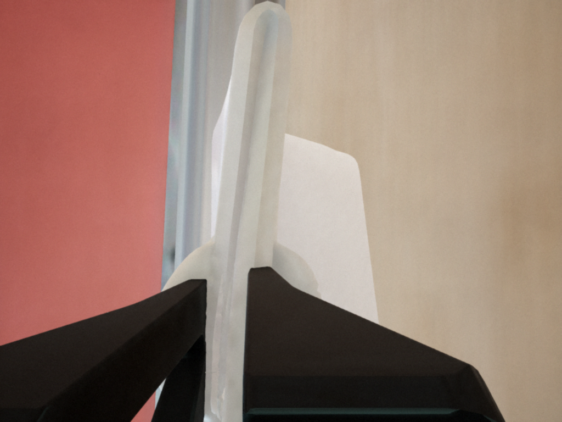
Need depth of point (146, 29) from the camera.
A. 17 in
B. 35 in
A.
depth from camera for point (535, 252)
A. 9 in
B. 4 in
A.
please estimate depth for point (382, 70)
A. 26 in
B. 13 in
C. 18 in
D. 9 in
B.
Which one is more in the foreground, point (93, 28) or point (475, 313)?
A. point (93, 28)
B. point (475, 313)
B.
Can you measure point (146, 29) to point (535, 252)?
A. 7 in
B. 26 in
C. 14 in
C.
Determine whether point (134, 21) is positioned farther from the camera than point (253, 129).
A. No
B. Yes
B.
